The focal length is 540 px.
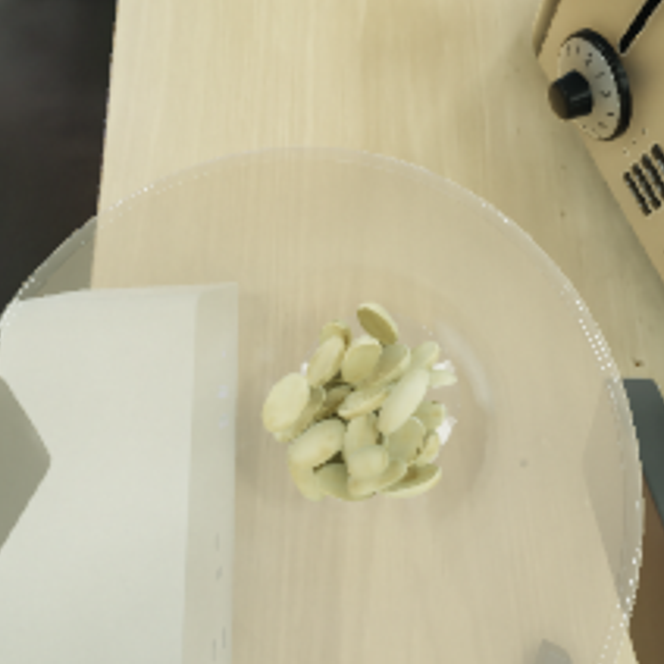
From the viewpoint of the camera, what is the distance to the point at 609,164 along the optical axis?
9.07 inches

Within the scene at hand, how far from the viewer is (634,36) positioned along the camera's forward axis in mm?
167

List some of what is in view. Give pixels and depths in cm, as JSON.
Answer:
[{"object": "pale green seeds", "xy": [396, 408], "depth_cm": 14.2}]

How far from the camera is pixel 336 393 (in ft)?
0.520

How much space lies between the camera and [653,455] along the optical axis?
6.3 centimetres

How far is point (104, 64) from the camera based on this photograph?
113.2cm

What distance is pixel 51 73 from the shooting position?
3.771 feet
